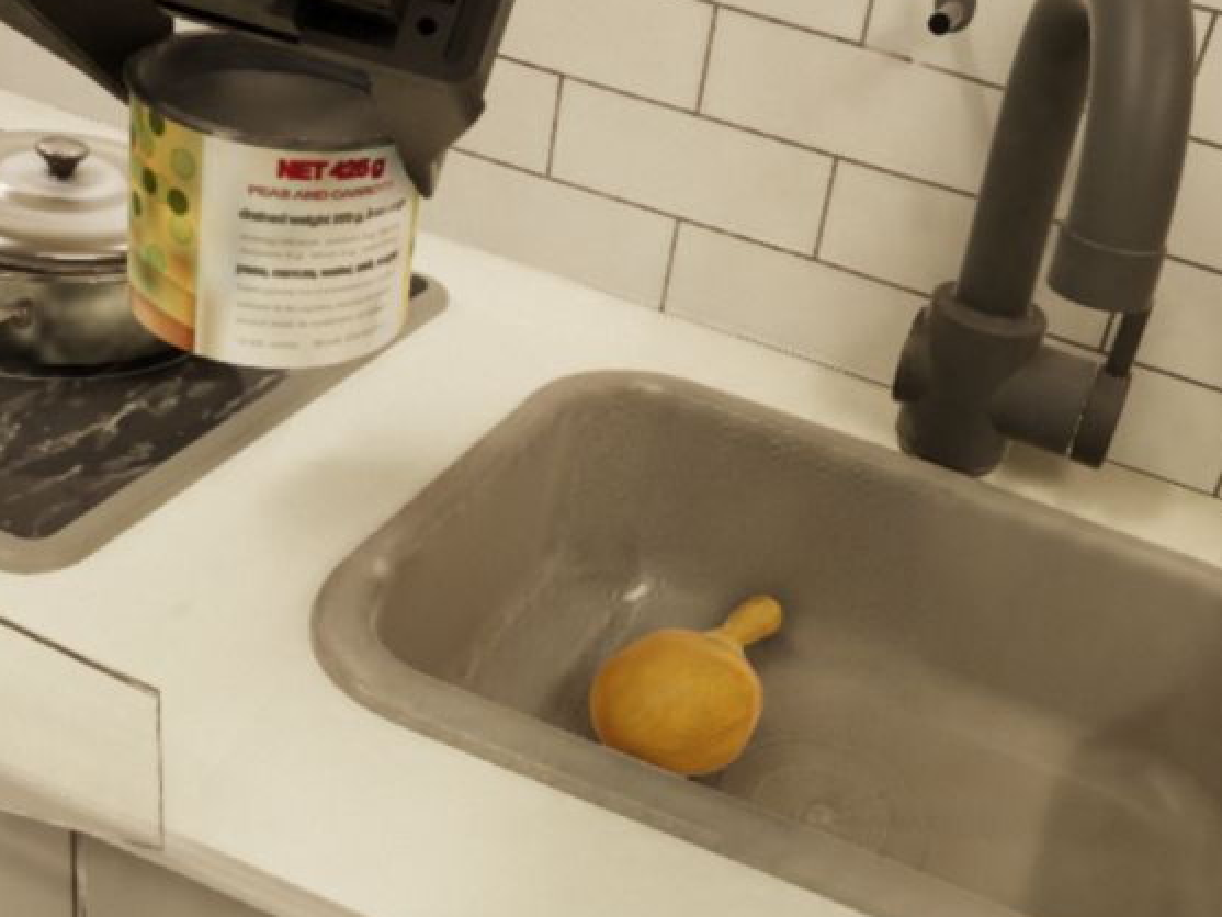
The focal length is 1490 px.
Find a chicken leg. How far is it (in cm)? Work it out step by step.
Pixel: (648, 718)
Edge pixels: (673, 629), (722, 767)
Apparent size = √((722 − 673)² + (767 − 629)²) = 146 px
Real size ≈ 4.1 cm
Depth = focal length × real size / apparent size = 1490 × 4.1 / 146 = 41.8 cm
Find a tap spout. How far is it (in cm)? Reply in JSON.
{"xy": [1073, 31], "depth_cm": 39.4}
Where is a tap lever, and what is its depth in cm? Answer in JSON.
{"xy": [1089, 426], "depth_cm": 44.5}
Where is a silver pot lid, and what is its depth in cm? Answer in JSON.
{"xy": [16, 174], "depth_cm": 42.0}
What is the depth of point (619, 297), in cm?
53.1
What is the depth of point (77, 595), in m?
0.339
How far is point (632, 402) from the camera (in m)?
0.468
